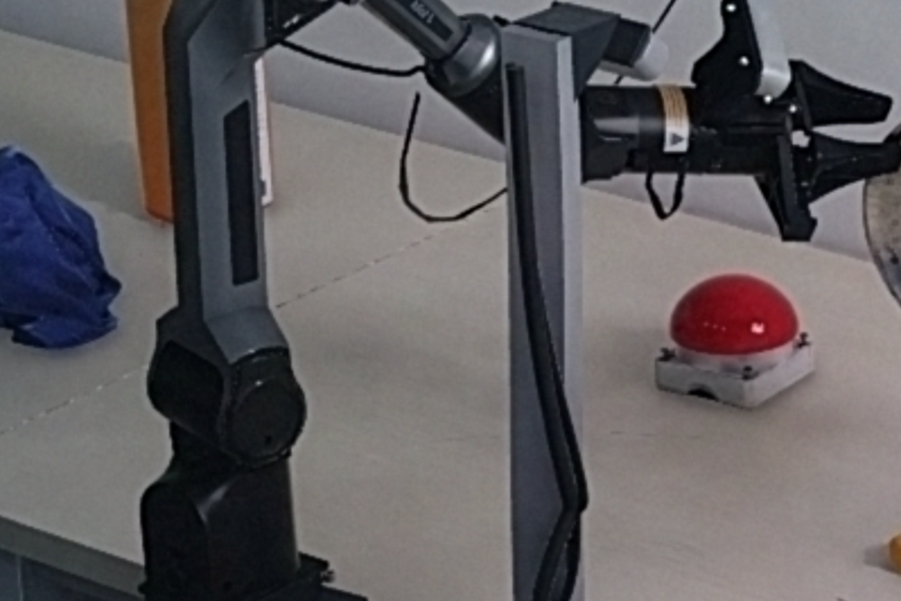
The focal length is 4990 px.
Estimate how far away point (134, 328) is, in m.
3.612
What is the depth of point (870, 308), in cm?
361.2
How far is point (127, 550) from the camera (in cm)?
326.5
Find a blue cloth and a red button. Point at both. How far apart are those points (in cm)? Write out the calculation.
Blue cloth: at (3, 208), depth ~ 363.5 cm
Red button: at (741, 317), depth ~ 344.0 cm
Gap in the image plane ~ 54.7 cm
Depth gap = 363.5 - 344.0 = 19.5 cm
Straight-line distance = sqrt(gap in the image plane**2 + depth gap**2) = sqrt(54.7**2 + 19.5**2) = 58.1 cm
